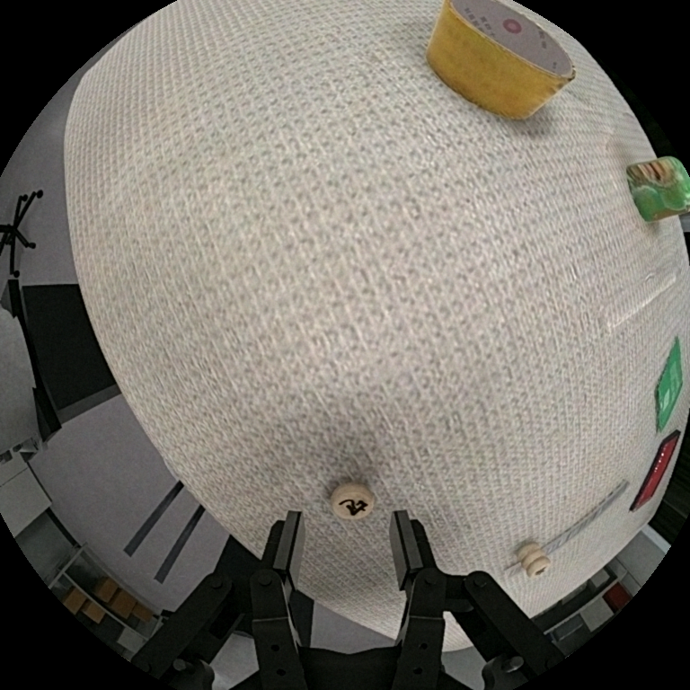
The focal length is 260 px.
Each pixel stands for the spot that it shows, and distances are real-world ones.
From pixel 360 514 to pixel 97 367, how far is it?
31.3 cm

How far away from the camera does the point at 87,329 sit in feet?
0.682

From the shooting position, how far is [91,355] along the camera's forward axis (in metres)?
0.204

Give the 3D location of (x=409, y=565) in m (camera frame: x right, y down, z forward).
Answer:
(0.025, 0.086, 0.076)

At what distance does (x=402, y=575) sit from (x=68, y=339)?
35.6 cm

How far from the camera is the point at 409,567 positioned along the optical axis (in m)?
0.075

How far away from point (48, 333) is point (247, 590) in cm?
30.3

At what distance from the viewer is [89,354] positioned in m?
0.202

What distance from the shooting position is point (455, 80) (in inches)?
3.49

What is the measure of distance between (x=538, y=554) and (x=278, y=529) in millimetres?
238

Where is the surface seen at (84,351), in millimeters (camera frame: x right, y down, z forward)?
(-295, 8, 196)

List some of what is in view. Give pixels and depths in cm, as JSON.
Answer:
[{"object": "yellow tape roll", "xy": [508, 94], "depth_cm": 7.9}, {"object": "grey stick", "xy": [577, 528], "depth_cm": 15.4}]

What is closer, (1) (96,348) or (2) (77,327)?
(2) (77,327)

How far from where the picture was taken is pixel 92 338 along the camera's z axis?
0.212 m

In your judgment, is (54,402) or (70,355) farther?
(70,355)

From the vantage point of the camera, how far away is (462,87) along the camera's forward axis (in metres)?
0.091

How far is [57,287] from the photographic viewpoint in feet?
0.555

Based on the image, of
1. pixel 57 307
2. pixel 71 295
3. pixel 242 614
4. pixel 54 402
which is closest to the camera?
pixel 242 614
